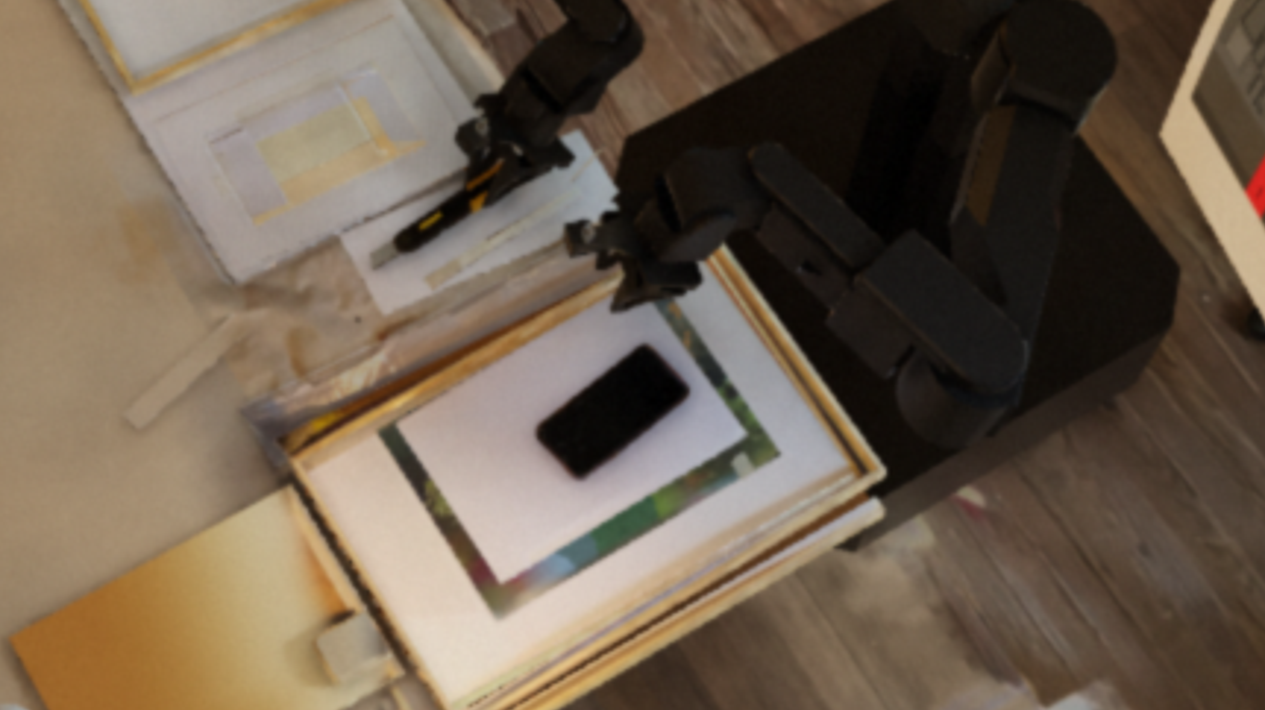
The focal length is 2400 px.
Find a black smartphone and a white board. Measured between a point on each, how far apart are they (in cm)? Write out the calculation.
Black smartphone: at (644, 391), depth ~ 239.3 cm
White board: at (391, 291), depth ~ 243.9 cm
Gap in the image plane ~ 27.9 cm
Depth gap = 243.9 - 239.3 = 4.6 cm
Total distance = sqrt(gap in the image plane**2 + depth gap**2) = sqrt(27.9**2 + 4.6**2) = 28.3 cm
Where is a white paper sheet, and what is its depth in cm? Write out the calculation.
Location: (468, 450)
Edges: (449, 502), (692, 356)
Size in pixels = sqrt((692 - 449)**2 + (502 - 356)**2) = 283 px
Physical size ~ 28.5 cm
Depth = focal length * physical size / size in pixels = 2400 * 28.5 / 283 = 241.7 cm
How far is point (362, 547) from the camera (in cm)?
231.2
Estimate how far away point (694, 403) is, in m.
2.401
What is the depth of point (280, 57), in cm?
252.7
